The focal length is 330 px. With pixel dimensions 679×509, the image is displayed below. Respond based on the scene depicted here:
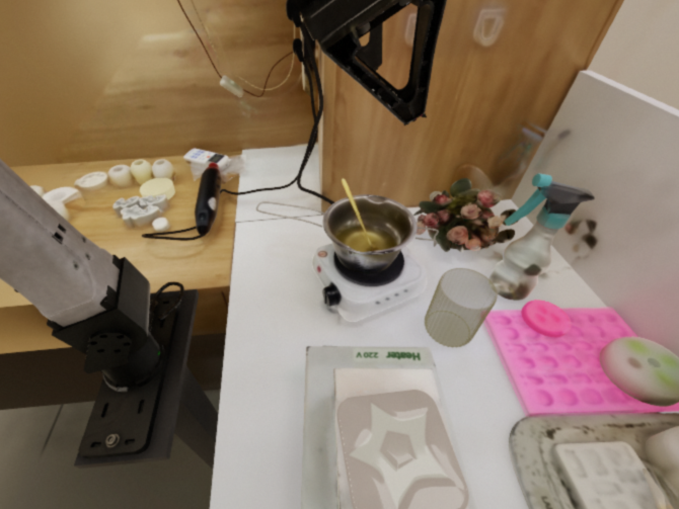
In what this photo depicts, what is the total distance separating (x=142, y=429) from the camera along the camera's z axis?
1.050 feet

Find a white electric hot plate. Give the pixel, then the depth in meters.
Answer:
(351, 294), 0.434 meters

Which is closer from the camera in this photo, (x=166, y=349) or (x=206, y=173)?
(x=166, y=349)

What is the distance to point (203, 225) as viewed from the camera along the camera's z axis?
54.5 cm

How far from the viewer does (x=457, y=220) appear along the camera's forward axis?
54.5 cm

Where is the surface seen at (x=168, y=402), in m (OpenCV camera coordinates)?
(-0.201, 0.171, 0.351)

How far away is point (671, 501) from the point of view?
33.3cm

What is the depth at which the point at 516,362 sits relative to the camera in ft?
1.393

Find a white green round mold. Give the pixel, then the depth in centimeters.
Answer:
[663,370], 40.3 centimeters

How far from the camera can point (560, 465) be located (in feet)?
1.111

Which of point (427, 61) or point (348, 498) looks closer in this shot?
point (427, 61)

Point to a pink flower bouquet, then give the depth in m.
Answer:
[451, 218], 0.549 m

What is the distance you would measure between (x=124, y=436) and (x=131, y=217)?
402 millimetres

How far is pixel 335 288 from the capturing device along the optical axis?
44.1cm

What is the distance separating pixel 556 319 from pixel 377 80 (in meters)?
0.423

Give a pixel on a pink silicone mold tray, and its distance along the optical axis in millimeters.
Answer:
[537,361], 427 millimeters

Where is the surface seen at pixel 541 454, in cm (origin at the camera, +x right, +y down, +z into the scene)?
(19.4, 19.9, 35.0)

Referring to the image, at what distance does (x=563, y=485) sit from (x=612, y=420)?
99 mm

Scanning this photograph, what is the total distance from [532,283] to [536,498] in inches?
9.99

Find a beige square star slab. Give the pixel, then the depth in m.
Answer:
(386, 458), 0.224 m

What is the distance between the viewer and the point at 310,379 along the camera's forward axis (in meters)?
0.329
